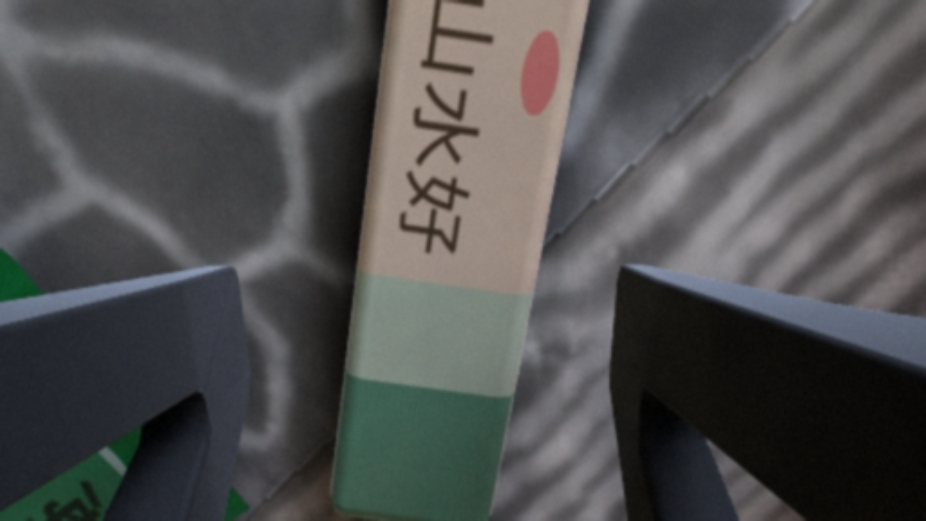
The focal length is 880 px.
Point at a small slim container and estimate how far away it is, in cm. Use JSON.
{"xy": [424, 268], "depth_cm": 9.7}
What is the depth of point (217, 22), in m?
0.099
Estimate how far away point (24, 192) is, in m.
0.105
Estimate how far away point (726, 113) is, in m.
0.103
